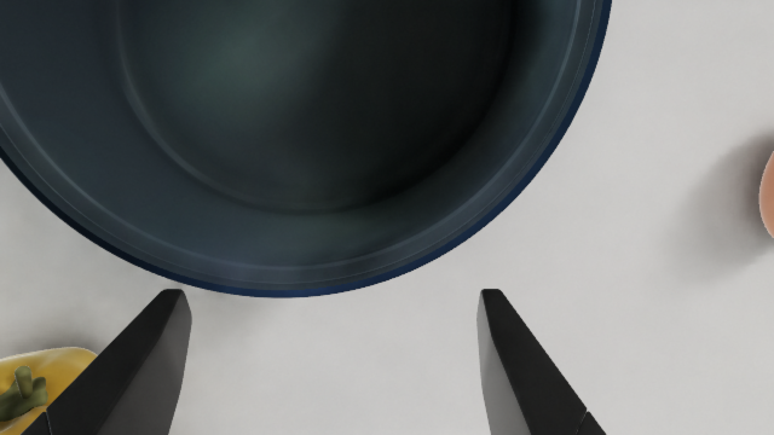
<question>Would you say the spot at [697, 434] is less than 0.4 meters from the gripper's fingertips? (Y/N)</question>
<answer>Y</answer>
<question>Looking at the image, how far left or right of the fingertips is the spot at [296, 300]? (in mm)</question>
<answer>Left: 27 millimeters</answer>
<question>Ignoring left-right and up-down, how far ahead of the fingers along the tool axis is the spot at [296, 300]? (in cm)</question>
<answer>8.4 centimeters</answer>
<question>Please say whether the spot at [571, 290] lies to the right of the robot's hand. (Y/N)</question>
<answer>Y</answer>
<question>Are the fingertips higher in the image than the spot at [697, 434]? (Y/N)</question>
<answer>Y</answer>
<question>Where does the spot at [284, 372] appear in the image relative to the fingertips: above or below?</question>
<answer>Below</answer>
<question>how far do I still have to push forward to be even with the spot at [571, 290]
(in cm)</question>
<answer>8.6 centimeters</answer>
